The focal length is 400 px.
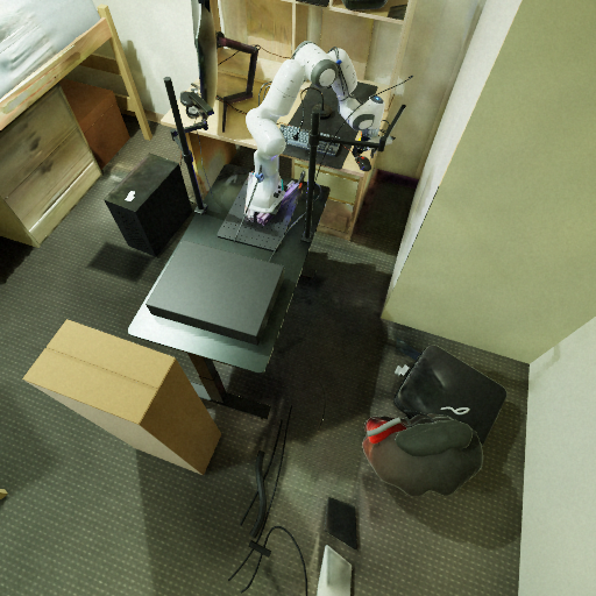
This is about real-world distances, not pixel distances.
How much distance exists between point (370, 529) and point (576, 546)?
84.3cm

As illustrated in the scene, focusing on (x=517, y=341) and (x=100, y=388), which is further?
(x=517, y=341)

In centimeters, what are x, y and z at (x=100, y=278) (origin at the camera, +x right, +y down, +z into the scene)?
(-131.0, -12.7, 265.3)

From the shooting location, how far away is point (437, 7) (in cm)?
216.1

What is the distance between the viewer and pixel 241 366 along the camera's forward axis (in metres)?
1.58

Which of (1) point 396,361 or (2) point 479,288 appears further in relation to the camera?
(1) point 396,361

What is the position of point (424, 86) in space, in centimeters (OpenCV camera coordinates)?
(79.6, -133.1, 251.8)

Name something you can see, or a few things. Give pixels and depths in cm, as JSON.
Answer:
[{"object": "rucksack", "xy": [428, 440], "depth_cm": 176.3}, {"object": "monitor", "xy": [208, 83], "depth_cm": 199.2}, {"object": "carton", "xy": [123, 403], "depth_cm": 117.8}, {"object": "white box", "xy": [330, 559], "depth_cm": 185.0}]

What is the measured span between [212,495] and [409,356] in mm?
1337

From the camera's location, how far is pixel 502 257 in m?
1.80

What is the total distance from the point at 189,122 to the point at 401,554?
2.53 meters

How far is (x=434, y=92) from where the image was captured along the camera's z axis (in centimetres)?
252.5

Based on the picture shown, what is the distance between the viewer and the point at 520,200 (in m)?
1.53

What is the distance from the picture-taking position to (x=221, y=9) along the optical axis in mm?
2554

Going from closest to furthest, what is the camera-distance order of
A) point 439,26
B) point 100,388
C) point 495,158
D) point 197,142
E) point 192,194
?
point 100,388 < point 495,158 < point 439,26 < point 197,142 < point 192,194

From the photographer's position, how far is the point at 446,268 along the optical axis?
197.4cm

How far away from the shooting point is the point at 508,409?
2268 millimetres

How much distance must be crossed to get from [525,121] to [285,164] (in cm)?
222.1
